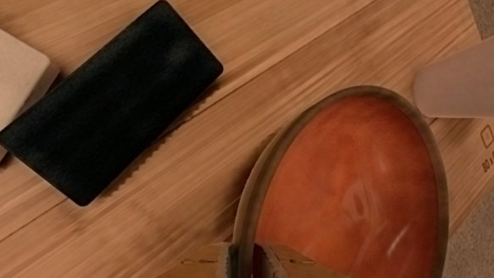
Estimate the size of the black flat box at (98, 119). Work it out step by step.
Real size ≈ 12.8 cm
Edge pixels: (37, 173), (196, 35)
Size in pixels = √((196 - 37)² + (173 - 35)²) = 211 px
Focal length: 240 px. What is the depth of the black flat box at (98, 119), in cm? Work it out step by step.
Distance from the camera = focal length · real size / size in pixels = 240 · 12.8 / 211 = 14.6 cm
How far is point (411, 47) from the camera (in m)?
0.270
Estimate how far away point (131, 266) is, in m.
0.173
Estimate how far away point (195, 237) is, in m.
0.189
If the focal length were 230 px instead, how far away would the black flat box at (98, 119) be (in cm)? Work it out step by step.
Distance from the camera = focal length · real size / size in pixels = 230 · 12.8 / 211 = 14.0 cm
